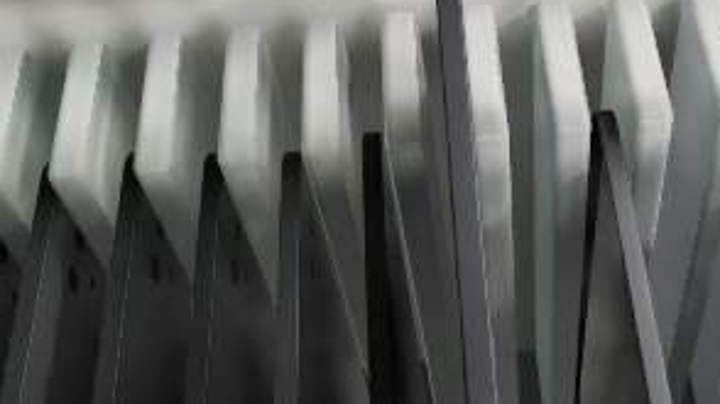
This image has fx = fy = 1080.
Check whether the distance from the camera to the point at x=13, y=297 is below 20 inches. Reply YES or NO. Answer: YES
Please compute the straight-line distance between the point at x=13, y=297 and the point at x=348, y=96. Give it in inches. Answer: 4.5 inches
Of the point at x=664, y=260 and the point at x=263, y=28, which has the smaller depth? Answer: the point at x=263, y=28
What's the depth of the point at x=657, y=194 in this frame? Give it in inches. Answer: 12.2 inches
Can you tell how far the point at x=542, y=47 is from the camera? Give it in inches. Answer: 12.0 inches
What depth would a depth sensor at the camera report for the point at x=348, y=96? Give it in inches. Answer: 12.8 inches
From the camera, how far is the point at x=319, y=282? Give it in inches. Answer: 12.7 inches
